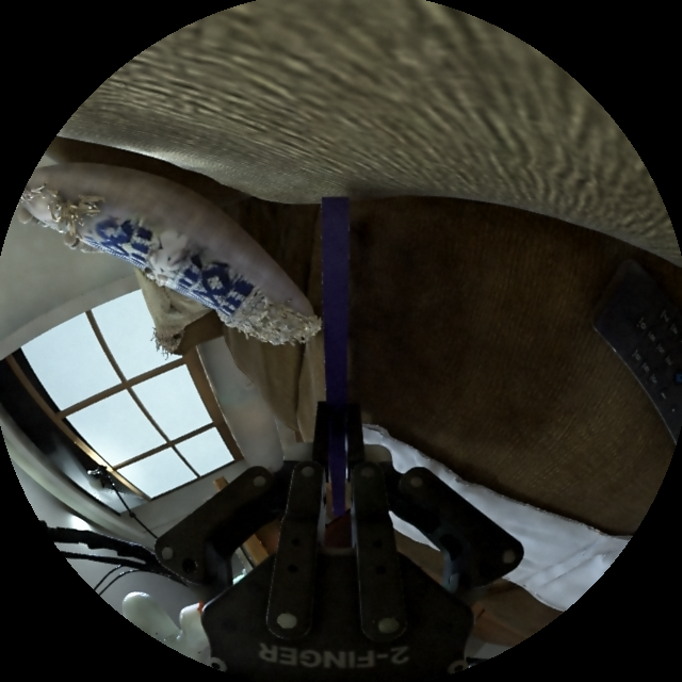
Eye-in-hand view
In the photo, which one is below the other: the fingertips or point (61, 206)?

the fingertips

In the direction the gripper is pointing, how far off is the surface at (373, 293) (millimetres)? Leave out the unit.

130

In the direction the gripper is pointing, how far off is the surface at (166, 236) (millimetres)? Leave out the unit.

99

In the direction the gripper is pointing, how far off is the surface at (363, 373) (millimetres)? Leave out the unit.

127

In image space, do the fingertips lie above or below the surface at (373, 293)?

below

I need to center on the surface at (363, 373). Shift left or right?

right

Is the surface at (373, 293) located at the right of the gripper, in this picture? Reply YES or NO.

YES

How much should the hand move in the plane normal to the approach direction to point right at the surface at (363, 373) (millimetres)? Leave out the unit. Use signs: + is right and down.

(27, 64)

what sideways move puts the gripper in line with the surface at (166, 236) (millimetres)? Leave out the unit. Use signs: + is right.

-158

